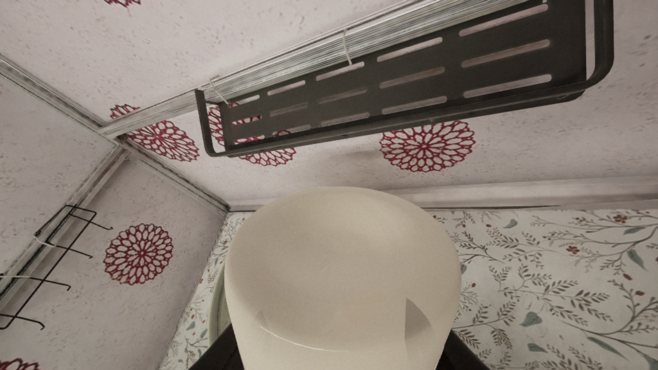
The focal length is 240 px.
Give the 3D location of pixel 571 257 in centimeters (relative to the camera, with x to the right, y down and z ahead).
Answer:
(41.4, 12.4, 40.9)

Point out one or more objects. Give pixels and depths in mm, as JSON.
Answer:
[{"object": "black wire rack", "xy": [49, 243], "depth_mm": 510}, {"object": "gray wall shelf", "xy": [571, 86], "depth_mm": 190}]

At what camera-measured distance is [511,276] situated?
1.411 ft

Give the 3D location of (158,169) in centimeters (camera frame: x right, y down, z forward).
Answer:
(-51.5, -4.6, 72.3)

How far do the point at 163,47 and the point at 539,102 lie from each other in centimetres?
51.8

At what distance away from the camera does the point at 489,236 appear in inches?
18.88

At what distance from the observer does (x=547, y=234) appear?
1.447ft

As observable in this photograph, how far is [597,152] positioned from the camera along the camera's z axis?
0.396 m

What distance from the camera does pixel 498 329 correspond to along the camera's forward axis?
399 mm

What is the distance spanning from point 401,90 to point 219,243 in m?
0.766

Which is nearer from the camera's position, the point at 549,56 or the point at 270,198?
the point at 549,56

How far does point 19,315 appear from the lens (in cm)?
49.7

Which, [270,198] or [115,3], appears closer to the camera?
[115,3]

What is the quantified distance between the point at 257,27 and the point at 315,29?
0.268 feet

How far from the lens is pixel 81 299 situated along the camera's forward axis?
0.579m

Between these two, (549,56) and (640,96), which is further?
(640,96)

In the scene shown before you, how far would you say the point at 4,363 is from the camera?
0.478 meters

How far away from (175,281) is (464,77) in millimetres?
923
